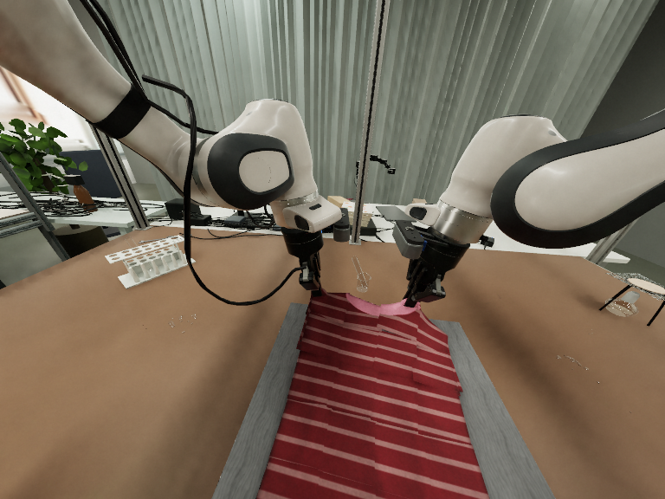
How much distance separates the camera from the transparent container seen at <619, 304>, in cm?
It's about 67.6 centimetres away.

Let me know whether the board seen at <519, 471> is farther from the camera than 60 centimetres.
Nope.

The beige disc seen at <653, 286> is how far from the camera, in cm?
About 63.7 centimetres from the camera.

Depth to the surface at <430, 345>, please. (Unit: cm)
It's about 43.5 centimetres away.

